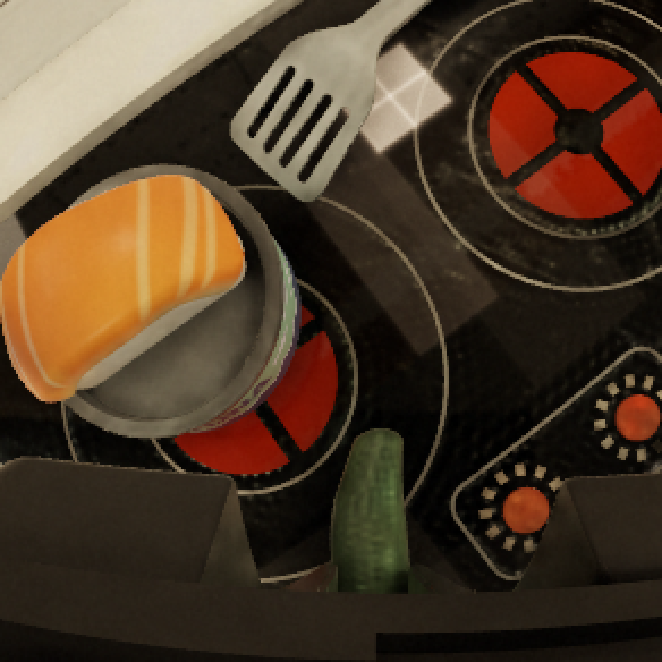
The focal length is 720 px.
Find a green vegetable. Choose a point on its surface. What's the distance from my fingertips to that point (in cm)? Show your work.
Where the fingertips would meet: pixel (370, 578), depth ≈ 14.9 cm
Green vegetable: pixel (377, 529), depth ≈ 14.8 cm
Ahead = object depth − fingertip depth = 14.8 − 14.9 = -0.1 cm
Right of the fingertips ≈ 0.1 cm
Down from the fingertips ≈ -1.3 cm
Straight-line distance = √(ahead² + right² + down²) = √((-0.1)² + 0.1² + (-1.3)²) = 1.3 cm
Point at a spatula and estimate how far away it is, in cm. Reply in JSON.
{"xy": [352, 69], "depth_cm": 18.8}
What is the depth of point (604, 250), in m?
0.18
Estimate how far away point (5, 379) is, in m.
0.19
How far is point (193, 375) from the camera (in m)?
0.16
